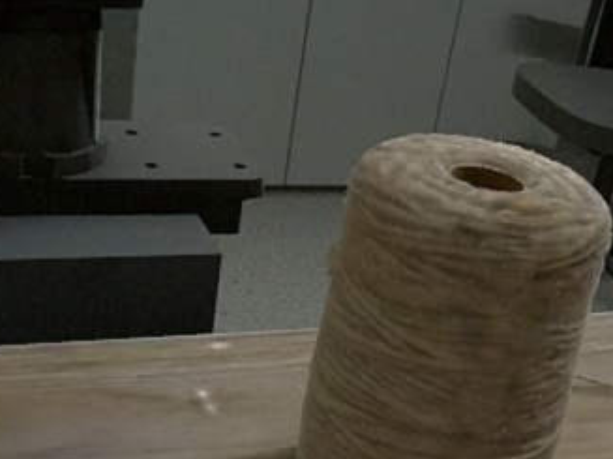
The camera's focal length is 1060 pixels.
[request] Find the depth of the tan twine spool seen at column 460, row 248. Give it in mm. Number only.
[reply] 238
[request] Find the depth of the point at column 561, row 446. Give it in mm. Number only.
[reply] 343
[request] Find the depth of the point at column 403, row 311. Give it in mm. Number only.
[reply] 249
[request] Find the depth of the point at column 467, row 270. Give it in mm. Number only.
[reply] 239
